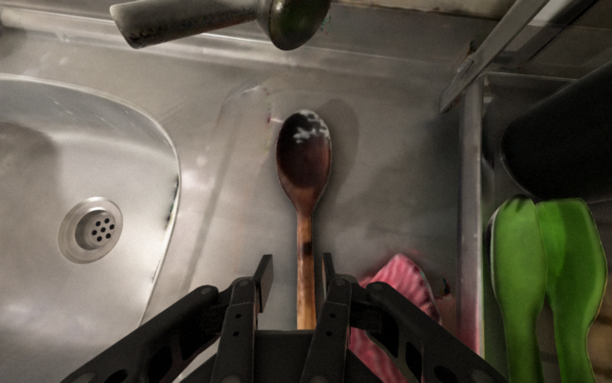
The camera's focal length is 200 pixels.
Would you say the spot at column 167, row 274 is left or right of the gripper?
left
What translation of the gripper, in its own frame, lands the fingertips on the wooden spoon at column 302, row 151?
0.2 cm right, then 9.0 cm up, then 5.4 cm forward
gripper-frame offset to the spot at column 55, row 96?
31.9 cm left, then 16.4 cm up, then 12.1 cm forward
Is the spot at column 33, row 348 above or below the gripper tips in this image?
below
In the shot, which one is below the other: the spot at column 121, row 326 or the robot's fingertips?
the spot at column 121, row 326
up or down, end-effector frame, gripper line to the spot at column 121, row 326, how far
14.4 cm down
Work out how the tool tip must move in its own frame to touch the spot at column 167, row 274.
12.0 cm left, then 2.2 cm down, then 2.1 cm forward
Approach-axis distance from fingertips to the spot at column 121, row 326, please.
9.7 cm
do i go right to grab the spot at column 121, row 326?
no
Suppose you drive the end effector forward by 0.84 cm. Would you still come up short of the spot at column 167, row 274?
yes
